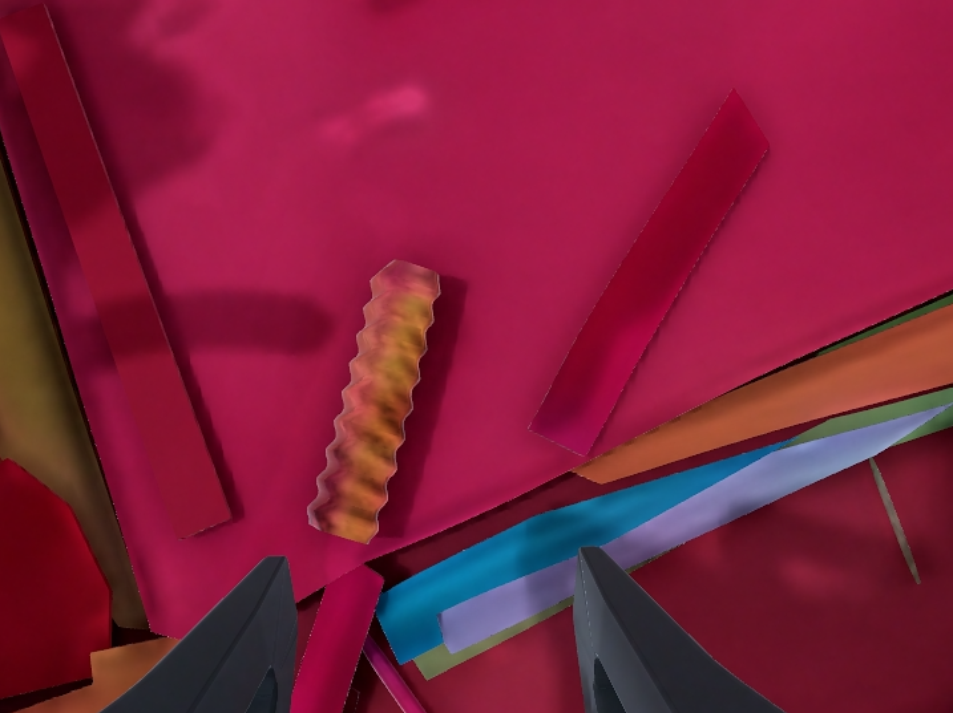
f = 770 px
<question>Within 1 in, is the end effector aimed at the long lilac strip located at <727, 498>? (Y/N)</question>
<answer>N.</answer>
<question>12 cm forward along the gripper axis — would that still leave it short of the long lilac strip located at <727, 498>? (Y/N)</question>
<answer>N.</answer>
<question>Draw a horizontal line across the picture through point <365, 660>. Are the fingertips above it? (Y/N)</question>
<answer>Y.</answer>
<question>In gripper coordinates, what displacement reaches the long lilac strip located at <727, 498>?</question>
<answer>The hand-frame displacement from the fingertips to the long lilac strip located at <727, 498> is 69 mm to the right, 35 mm down and 60 mm forward.</answer>
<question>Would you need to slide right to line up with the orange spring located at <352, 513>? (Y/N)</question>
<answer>N.</answer>
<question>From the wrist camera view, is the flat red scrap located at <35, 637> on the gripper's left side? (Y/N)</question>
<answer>Y.</answer>
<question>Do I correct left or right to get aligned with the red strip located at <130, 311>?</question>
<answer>I'd say left.</answer>
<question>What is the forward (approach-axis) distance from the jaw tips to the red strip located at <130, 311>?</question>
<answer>The red strip located at <130, 311>: 84 mm.</answer>
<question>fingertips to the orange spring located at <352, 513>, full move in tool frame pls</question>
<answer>Shift 17 mm to the left, 25 mm down and 45 mm forward.</answer>
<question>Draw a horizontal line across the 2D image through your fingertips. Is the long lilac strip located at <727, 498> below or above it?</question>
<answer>In the 2D image, the long lilac strip located at <727, 498> is above the fingertips.</answer>
